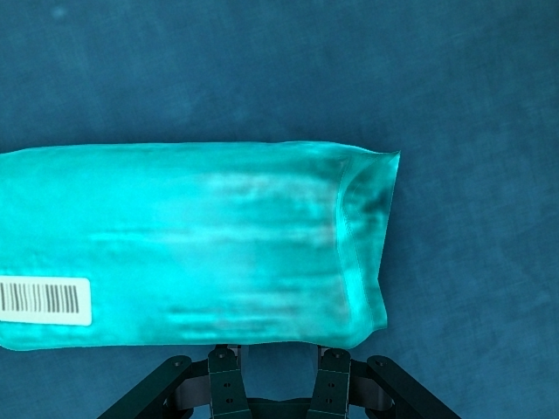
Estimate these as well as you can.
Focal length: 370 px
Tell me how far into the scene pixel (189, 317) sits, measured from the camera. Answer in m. Depth: 0.167 m.
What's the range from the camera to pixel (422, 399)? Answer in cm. About 13.8 cm from the camera.
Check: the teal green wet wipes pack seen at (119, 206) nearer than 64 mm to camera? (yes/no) No
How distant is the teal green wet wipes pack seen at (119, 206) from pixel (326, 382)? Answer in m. I get 0.110 m.
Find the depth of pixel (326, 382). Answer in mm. The depth is 140 mm.
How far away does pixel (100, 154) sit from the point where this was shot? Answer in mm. Roughly 163 mm.
